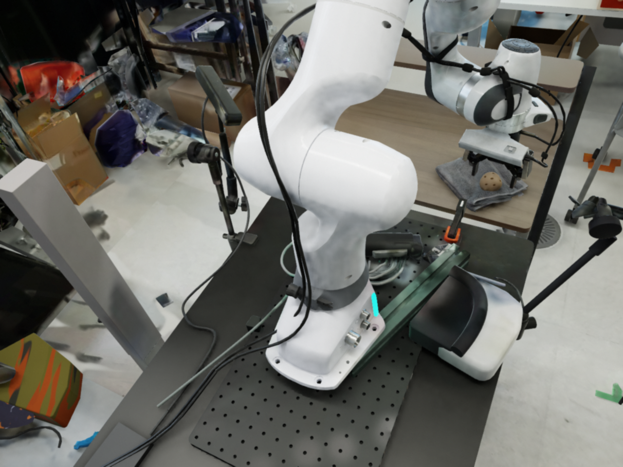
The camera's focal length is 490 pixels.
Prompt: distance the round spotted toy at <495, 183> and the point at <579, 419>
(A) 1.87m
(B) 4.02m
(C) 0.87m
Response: (C)

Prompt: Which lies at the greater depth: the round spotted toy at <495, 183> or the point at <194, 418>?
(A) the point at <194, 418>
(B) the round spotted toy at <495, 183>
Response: (B)

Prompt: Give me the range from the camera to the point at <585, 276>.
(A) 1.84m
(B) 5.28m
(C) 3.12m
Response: (A)

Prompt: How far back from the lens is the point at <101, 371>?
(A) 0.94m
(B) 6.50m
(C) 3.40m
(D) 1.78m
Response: (D)

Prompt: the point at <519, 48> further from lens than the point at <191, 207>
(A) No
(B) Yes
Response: (A)

